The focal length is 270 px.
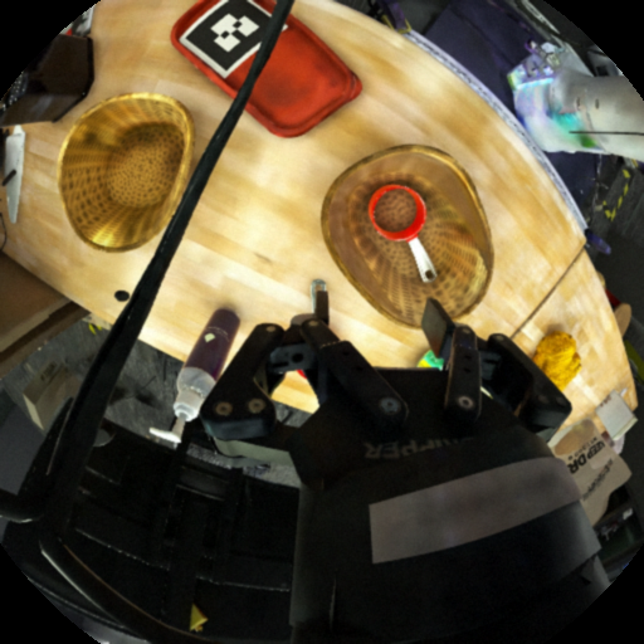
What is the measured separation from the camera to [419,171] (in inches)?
9.61

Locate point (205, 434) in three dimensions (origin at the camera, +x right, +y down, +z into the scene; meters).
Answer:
(-0.579, 0.560, 1.174)

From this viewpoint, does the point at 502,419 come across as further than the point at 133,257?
No

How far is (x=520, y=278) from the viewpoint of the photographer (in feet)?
1.144

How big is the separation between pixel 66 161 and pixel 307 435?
0.405 metres

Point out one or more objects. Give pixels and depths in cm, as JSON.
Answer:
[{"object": "red cup", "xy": [419, 257], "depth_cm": 30.0}, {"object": "white box", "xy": [611, 415], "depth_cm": 52.4}, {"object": "purple pump bottle", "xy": [223, 321], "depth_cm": 34.9}, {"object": "wicker basket", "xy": [121, 152], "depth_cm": 23.6}]

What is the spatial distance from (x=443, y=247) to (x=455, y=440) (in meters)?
0.300

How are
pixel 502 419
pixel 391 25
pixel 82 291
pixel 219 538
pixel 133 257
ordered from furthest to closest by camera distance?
pixel 219 538, pixel 82 291, pixel 133 257, pixel 391 25, pixel 502 419

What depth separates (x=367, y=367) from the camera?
8.9cm

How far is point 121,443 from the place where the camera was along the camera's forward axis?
0.846 meters

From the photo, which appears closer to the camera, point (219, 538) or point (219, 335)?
point (219, 335)

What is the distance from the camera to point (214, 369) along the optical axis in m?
0.289

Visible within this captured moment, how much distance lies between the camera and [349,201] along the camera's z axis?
0.273m

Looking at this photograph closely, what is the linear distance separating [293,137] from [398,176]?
0.126 m

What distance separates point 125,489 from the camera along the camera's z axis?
2.348 ft

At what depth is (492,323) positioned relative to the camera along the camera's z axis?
1.310 feet

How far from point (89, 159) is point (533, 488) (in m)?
0.450

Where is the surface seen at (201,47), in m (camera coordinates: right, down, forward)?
(-0.139, -0.317, 0.170)
